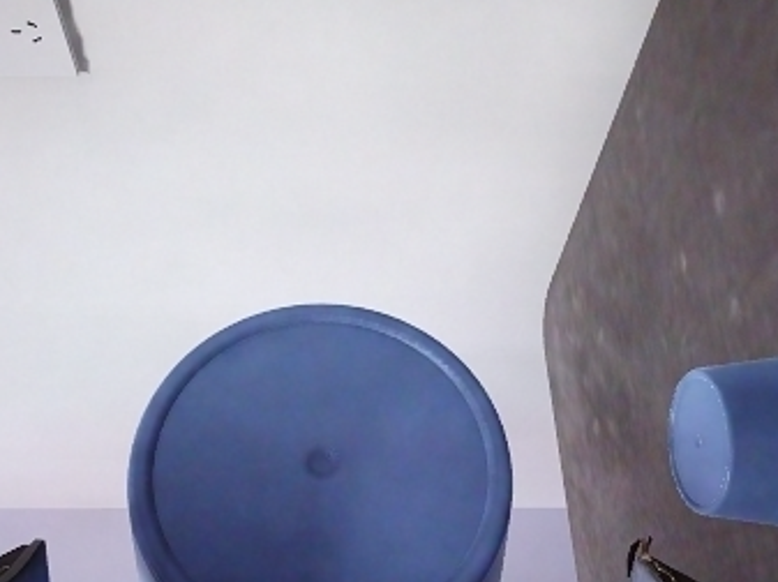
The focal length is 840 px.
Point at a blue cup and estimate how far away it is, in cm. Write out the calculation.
Pixel: (255, 456)
Endpoints: (132, 534), (507, 534)
Apparent size = 507 - 132 = 375 px
True size ≈ 5.1 cm
Distance = focal length × true size / apparent size = 840 × 5.1 / 375 = 11.4 cm
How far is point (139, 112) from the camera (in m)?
0.73
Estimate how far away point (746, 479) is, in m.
0.29
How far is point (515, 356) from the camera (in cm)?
109.7
